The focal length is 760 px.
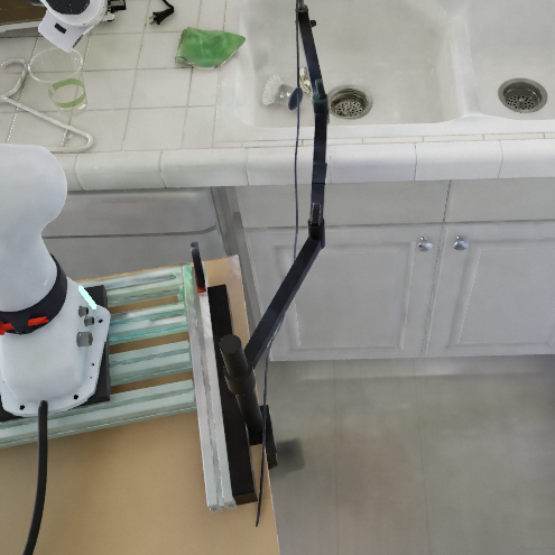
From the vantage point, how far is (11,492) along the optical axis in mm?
1156

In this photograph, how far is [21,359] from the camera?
1.124m

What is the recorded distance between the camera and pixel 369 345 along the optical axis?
200.3 centimetres

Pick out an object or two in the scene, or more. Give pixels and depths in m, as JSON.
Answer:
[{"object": "green cloth", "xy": [192, 54], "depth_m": 1.527}, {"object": "clear plastic cup", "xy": [66, 91], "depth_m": 1.408}, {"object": "sink cabinet door", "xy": [480, 265], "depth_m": 1.663}]

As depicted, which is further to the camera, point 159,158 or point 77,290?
point 159,158

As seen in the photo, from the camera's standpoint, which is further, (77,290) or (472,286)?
(472,286)

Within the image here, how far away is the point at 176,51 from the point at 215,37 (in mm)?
85

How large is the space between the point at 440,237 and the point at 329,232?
9.36 inches

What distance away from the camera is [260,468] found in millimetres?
1137

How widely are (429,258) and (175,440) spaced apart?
29.10 inches

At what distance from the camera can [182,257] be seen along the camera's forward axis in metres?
1.628

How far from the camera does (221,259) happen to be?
1352 millimetres

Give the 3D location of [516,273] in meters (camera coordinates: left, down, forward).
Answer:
(-0.543, -0.010, 1.686)

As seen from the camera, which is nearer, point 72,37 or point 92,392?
point 92,392

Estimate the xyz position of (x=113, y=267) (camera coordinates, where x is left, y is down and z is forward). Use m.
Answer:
(0.354, -0.023, 1.668)

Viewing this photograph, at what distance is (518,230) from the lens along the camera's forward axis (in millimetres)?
1551

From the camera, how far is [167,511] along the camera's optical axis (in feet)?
3.662

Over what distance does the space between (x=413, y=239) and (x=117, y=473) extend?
77.7 cm
